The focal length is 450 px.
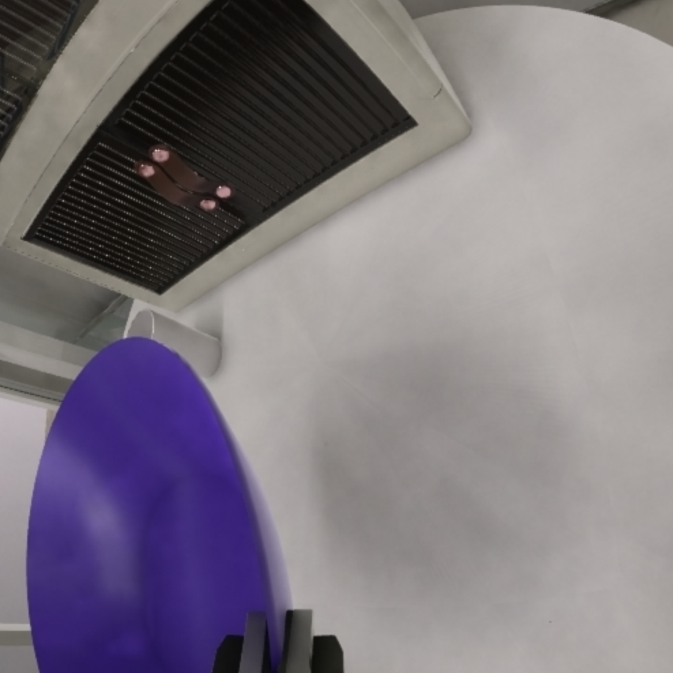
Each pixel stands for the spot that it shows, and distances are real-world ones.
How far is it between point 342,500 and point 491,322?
19.4 cm

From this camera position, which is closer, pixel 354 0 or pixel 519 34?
pixel 354 0

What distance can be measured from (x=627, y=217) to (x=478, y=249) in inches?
4.93

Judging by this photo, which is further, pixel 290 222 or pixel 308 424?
pixel 290 222

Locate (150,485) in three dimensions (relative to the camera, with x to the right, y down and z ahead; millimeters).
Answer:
(-91, 74, 200)

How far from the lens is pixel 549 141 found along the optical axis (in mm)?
330

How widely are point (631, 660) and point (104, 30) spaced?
558 millimetres

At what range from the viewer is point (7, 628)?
3.469 ft

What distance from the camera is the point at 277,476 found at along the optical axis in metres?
0.422

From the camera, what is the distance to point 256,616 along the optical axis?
0.089m

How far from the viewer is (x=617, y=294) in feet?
0.895

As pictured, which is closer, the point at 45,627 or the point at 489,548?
the point at 45,627

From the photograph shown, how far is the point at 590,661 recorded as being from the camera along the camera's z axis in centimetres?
21.3

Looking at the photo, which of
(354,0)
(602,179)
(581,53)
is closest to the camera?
(354,0)

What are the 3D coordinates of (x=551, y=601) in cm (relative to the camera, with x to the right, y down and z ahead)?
(14.5, 18.2, 24.5)

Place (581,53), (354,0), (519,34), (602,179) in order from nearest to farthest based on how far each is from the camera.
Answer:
(354,0) < (602,179) < (581,53) < (519,34)

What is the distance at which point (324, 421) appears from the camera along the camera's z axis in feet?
1.327

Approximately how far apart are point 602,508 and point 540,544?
0.049 meters

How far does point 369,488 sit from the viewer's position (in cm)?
35.8

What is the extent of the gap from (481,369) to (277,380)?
0.214 meters

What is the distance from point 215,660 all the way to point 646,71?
1.540 ft

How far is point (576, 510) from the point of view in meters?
0.255

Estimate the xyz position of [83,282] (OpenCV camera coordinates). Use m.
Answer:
(-0.676, -0.138, 1.066)
